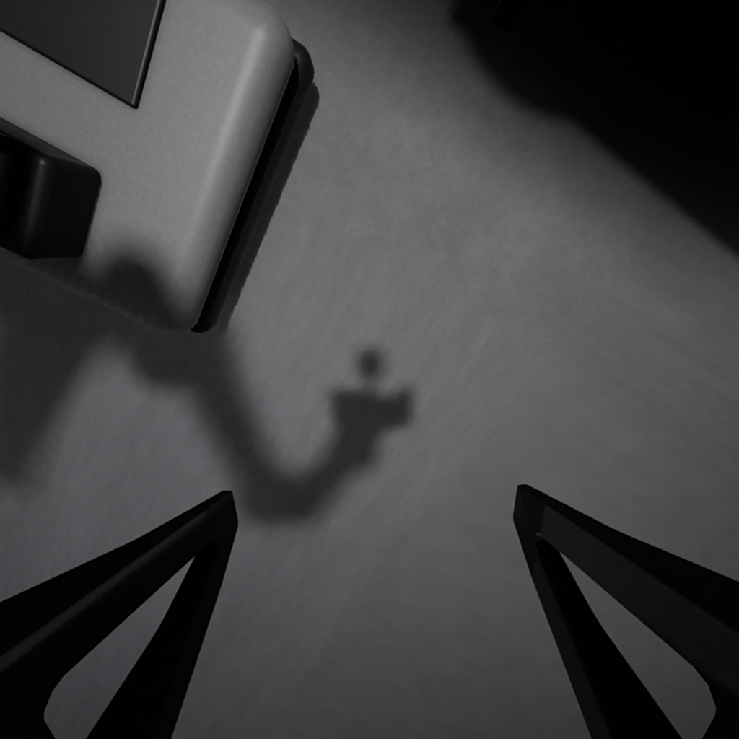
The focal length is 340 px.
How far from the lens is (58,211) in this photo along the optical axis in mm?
427

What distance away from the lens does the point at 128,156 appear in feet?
1.499

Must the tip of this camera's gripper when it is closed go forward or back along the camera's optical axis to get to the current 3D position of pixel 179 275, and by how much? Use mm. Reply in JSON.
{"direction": "forward", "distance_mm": 402}

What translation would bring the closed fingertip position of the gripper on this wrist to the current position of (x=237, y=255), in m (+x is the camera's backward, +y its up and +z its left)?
(-0.488, 0.242, 0.233)

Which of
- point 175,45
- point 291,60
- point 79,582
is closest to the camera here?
point 79,582

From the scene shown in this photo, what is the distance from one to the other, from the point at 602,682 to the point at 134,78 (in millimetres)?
647

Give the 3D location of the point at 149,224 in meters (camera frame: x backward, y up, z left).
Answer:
(-0.486, 0.205, 0.312)

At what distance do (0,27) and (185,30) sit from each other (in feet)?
0.711

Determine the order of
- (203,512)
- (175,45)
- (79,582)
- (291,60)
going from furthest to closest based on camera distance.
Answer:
(291,60) → (175,45) → (203,512) → (79,582)

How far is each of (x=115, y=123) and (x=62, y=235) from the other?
16.1 cm

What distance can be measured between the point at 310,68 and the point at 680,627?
68.0 centimetres

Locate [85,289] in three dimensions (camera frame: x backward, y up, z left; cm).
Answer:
(-52.0, 12.2, 43.1)

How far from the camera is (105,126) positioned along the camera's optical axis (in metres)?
0.446

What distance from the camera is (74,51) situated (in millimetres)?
413

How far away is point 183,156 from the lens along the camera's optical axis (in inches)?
17.98

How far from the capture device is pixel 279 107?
0.510 meters

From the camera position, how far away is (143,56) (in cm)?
41.5

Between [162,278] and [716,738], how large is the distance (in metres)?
0.614

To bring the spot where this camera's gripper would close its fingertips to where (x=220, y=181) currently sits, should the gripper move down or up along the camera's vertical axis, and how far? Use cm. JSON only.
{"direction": "up", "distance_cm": 30.2}

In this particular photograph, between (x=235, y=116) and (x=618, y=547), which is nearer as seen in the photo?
(x=618, y=547)

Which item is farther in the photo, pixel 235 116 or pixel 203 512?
pixel 235 116

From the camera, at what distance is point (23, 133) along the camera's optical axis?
42.3 centimetres

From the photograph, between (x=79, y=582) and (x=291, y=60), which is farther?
(x=291, y=60)

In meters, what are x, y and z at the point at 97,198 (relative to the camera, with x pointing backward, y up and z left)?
(-0.475, 0.236, 0.377)

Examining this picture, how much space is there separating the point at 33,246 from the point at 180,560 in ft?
1.768

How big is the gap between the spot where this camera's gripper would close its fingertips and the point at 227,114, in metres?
0.531

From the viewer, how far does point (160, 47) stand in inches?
16.43
